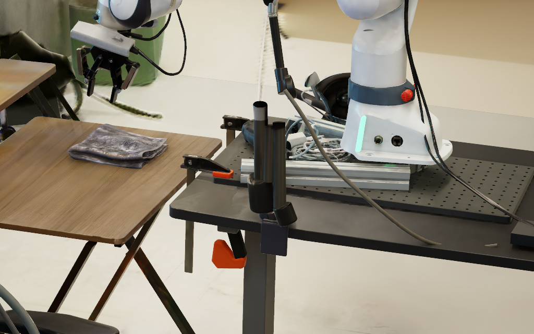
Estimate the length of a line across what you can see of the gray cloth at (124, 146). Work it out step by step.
True size ≈ 17.3 cm
Edge pixels: (84, 140), (161, 153)
Apparent size = √((161 - 84)² + (153 - 140)²) = 78 px
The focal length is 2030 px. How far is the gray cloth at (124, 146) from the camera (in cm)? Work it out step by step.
Depth = focal length · true size / apparent size = 2030 · 17.3 / 78 = 450.2 cm
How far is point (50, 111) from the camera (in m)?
4.649
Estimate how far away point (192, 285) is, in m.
5.525
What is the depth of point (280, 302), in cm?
543.0
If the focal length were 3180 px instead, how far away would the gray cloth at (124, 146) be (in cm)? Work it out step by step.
Depth = focal length · true size / apparent size = 3180 · 17.3 / 78 = 705.3 cm
